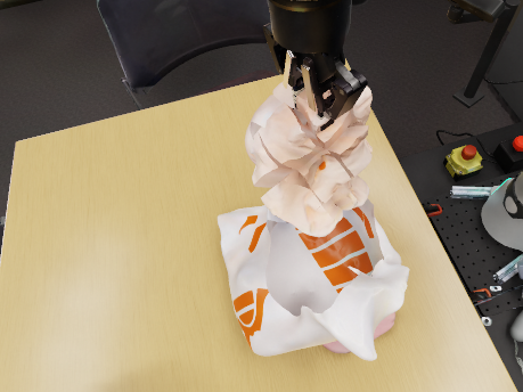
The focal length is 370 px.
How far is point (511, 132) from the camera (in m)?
1.052
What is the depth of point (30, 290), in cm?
77.2
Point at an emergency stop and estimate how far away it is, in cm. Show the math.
Pixel: (468, 157)
Edge pixels: (458, 148), (468, 177)
Span in the image = sqrt((468 - 458)^2 + (177 - 148)^2) = 31 px
Real span ≈ 8.2 cm
Depth = focal length * real span / span in the image = 370 * 8.2 / 31 = 97.9 cm
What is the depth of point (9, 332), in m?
0.731
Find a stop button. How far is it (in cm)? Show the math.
Pixel: (512, 153)
Edge pixels: (508, 140), (518, 169)
Span in the image = sqrt((518 - 508)^2 + (169 - 140)^2) = 31 px
Real span ≈ 8.1 cm
Depth = focal length * real span / span in the image = 370 * 8.1 / 31 = 96.7 cm
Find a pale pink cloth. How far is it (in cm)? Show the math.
Pixel: (302, 184)
Edge pixels: (249, 156), (368, 163)
Span in the image = sqrt((368 - 249)^2 + (163 - 156)^2) = 119 px
Real span ≈ 16.1 cm
Depth = focal length * real span / span in the image = 370 * 16.1 / 119 = 50.1 cm
